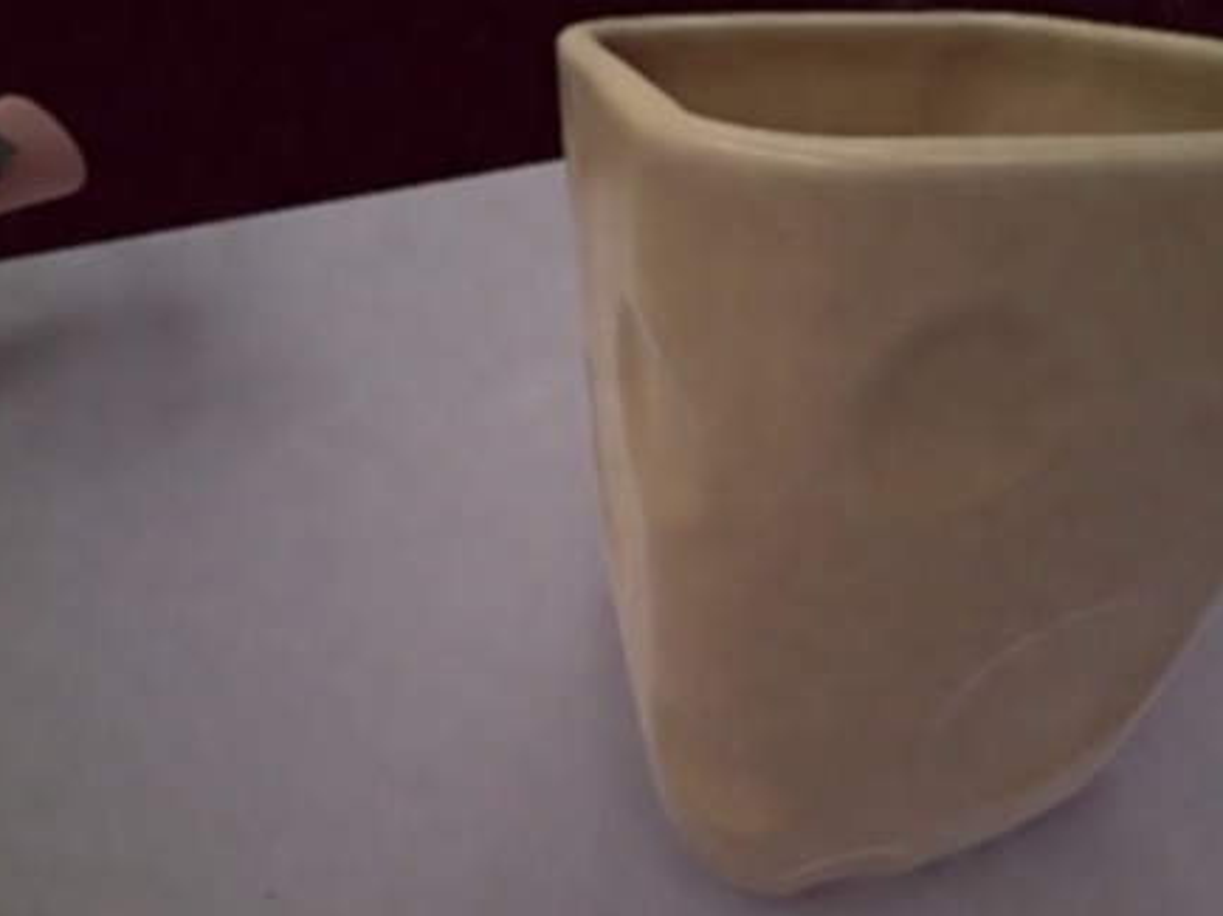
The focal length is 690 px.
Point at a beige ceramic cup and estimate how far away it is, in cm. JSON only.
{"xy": [804, 243], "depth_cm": 4.6}
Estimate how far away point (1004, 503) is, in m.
0.062
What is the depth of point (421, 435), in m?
0.200
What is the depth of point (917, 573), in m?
0.065
